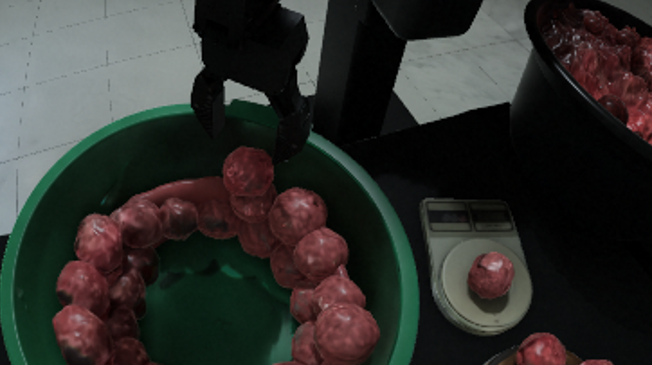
What depth does the camera see the white kitchen scale at? Round it. Tell me briefly.
It's about 25 inches away.

Does the meatball at <253, 168> measure less than 1 inch from side to side? Write 1 for yes and 0 for no.
0

Tell me the distance from the viewpoint to the large black bowl at <622, 175>. Round it. Tell me briefly.
Estimated at 23 inches.

